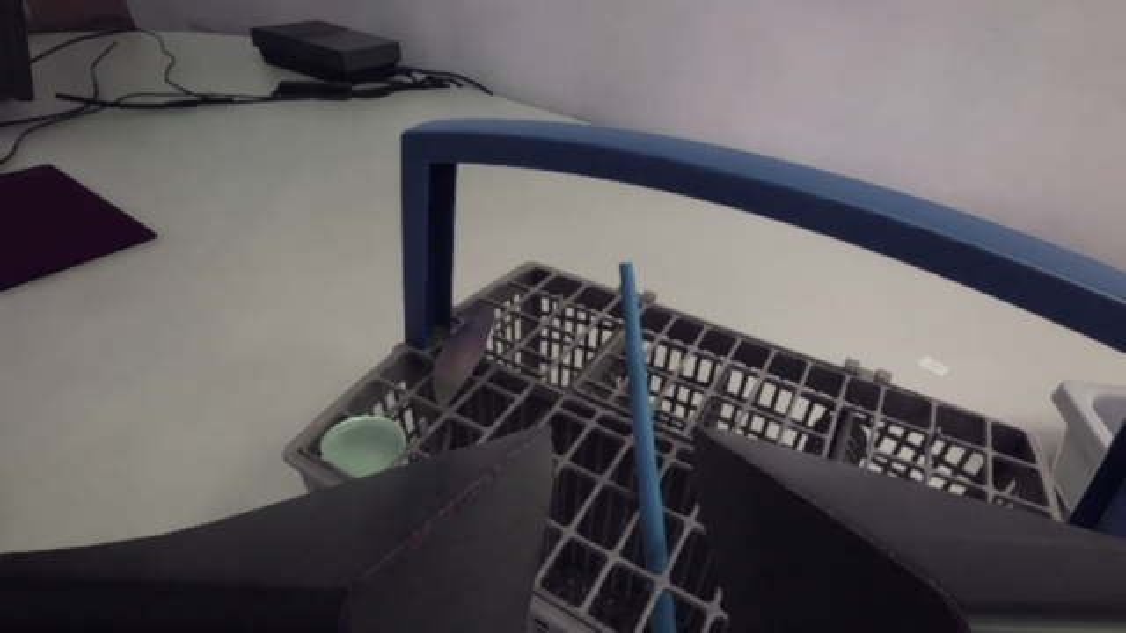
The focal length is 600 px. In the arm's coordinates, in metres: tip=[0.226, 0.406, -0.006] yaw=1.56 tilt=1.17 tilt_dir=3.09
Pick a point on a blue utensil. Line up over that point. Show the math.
Blue utensil: pixel (634, 345)
Going straight down, the gripper lands at: (595, 626)
Offset right in the image ≈ 0.005 m
Offset up in the image ≈ 0.049 m
Image right, in the arm's axes = (cos(yaw), sin(yaw)) = (cos(1.56), sin(1.56)) = (0.011, 1.000)
Image up, in the arm's axes = (-sin(yaw), cos(yaw)) = (-1.000, 0.011)
Move = offset right * image right + offset up * image up = 0.005 * (0.011, 1.000) + 0.049 * (-1.000, 0.011) = (-0.049, 0.006) m
Target = tip + move = (0.226, 0.406) + (-0.049, 0.006) = (0.177, 0.412) m
Distance to move = sqrt((-0.049)^2 + 0.006^2) = 0.049 m
Lined up already (within 0.02 m)? 0.049 >= 0.02, so no
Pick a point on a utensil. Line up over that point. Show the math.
Utensil: pixel (454, 354)
Going straight down, the gripper lands at: (595, 626)
Offset right in the image ≈ -0.050 m
Offset up in the image ≈ 0.077 m
Image right, in the arm's axes = (cos(yaw), sin(yaw)) = (cos(1.56), sin(1.56)) = (0.011, 1.000)
Image up, in the arm's axes = (-sin(yaw), cos(yaw)) = (-1.000, 0.011)
Move = offset right * image right + offset up * image up = -0.050 * (0.011, 1.000) + 0.077 * (-1.000, 0.011) = (-0.078, -0.049) m
Target = tip + move = (0.226, 0.406) + (-0.078, -0.049) = (0.148, 0.357) m
Distance to move = sqrt((-0.078)^2 + (-0.049)^2) = 0.092 m
Lined up already (within 0.02 m)? 0.092 >= 0.02, so no
